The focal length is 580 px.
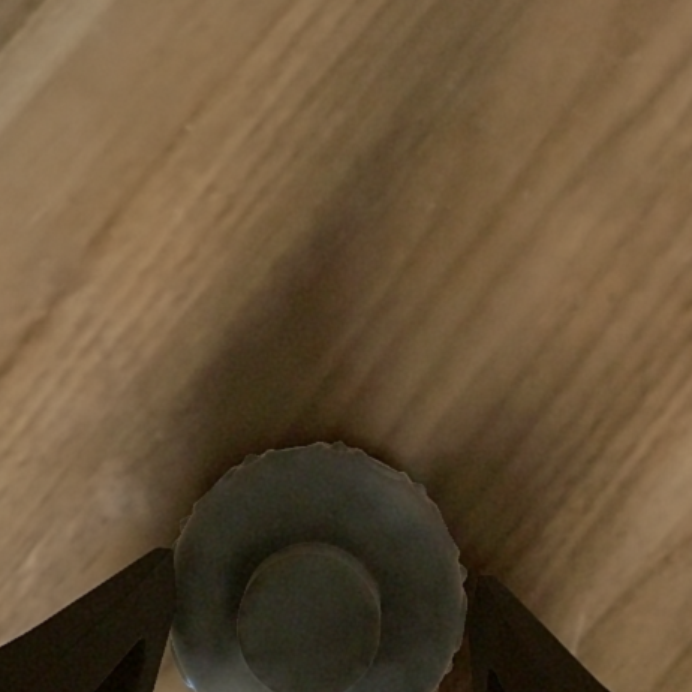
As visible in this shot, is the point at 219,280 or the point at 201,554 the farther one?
the point at 219,280

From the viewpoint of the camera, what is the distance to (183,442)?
131 millimetres

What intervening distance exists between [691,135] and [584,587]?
104mm

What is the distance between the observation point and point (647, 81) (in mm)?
134

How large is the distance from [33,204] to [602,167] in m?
0.131

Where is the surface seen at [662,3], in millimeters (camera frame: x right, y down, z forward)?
(73, -79, 135)

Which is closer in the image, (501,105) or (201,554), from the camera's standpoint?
(201,554)

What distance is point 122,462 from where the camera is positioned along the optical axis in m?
0.130

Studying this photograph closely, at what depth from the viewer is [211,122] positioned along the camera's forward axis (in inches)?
5.32

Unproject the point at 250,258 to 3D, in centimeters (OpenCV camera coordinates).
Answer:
(-2.2, -2.0, 13.3)

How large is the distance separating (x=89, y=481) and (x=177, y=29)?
0.350ft

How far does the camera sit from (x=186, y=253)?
13.3 centimetres

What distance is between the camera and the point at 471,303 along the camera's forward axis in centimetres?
13.1

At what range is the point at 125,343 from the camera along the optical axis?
5.20 inches

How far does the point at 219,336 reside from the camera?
5.19 inches

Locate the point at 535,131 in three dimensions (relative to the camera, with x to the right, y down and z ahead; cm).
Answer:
(4.3, -4.9, 13.4)

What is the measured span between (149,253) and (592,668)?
13.5 cm

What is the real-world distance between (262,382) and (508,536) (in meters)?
0.064

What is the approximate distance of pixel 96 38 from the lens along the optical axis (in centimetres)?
13.7

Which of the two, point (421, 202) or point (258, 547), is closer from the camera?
point (258, 547)

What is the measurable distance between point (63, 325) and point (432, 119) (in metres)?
0.097
